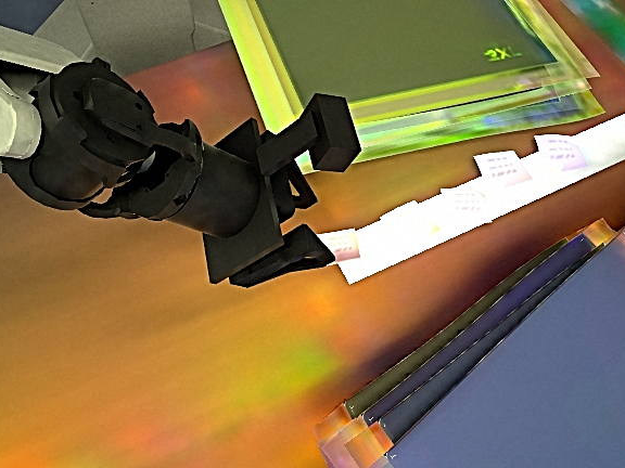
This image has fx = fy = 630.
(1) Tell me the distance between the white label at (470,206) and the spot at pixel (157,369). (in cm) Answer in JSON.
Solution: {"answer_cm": 32.4}
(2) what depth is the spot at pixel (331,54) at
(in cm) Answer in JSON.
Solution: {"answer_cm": 62.4}
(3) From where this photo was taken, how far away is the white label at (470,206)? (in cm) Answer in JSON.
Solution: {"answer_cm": 60.3}
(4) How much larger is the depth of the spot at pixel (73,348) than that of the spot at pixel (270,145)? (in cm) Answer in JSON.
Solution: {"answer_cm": 13.7}
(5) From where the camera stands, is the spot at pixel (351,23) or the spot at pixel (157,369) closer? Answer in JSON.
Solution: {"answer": "spot at pixel (157,369)"}
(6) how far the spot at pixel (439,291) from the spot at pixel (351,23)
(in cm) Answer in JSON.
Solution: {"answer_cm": 29.0}
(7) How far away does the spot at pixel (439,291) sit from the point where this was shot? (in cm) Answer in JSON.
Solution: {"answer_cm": 56.6}
